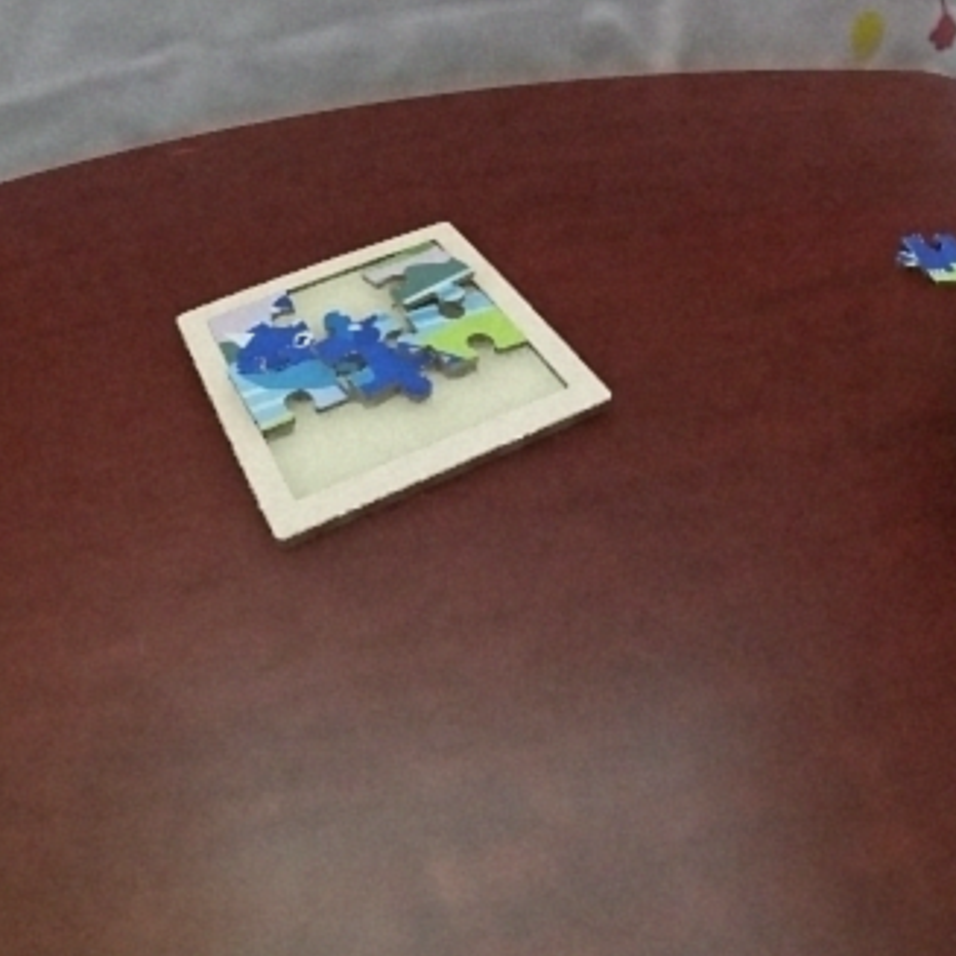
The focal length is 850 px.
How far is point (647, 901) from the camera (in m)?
0.163
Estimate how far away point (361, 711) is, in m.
0.196
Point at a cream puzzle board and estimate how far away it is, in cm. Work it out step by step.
Location: (521, 384)
Endpoints: (225, 435), (528, 304)
Span in pixels = sqrt((528 - 225)**2 + (435 - 304)**2) = 330 px
True span ~ 10.8 cm
Distance from the camera = focal length * true span / span in pixels = 850 * 10.8 / 330 = 27.8 cm
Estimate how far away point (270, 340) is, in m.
0.274
